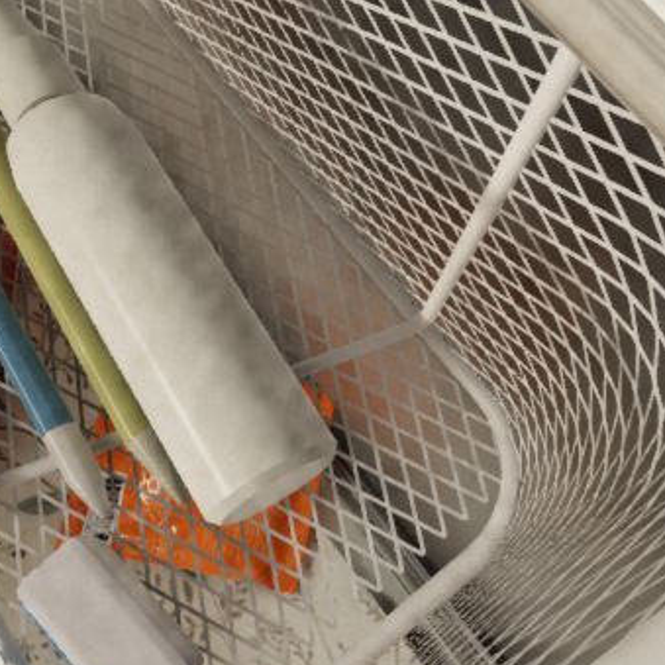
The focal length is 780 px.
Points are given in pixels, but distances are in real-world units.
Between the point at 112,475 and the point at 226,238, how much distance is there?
1.115 ft

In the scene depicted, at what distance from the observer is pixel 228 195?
0.403 meters

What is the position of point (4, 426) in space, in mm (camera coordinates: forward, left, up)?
(497, 213, -61)

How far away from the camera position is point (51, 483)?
485 mm

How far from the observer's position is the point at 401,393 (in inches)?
13.45

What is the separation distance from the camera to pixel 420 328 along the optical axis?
0.154 m

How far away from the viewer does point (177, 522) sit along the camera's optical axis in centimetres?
44.8

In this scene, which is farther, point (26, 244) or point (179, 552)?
point (179, 552)

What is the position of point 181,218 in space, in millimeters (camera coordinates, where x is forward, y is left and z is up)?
(139, 27, 20)

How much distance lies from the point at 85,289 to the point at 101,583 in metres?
0.050

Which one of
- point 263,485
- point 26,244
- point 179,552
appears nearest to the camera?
point 263,485

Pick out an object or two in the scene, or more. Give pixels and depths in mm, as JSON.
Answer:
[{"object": "rubber", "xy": [138, 654], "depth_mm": 119}, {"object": "blue pen", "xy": [10, 328], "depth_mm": 147}, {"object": "white bottle", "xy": [185, 289], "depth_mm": 130}]

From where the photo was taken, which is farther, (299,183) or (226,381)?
(299,183)

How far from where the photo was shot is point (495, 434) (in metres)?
0.149

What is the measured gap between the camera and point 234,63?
26.7 cm

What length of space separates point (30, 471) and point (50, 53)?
3.18 inches

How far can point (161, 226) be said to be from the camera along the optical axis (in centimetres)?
13.5

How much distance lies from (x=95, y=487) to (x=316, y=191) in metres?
0.075
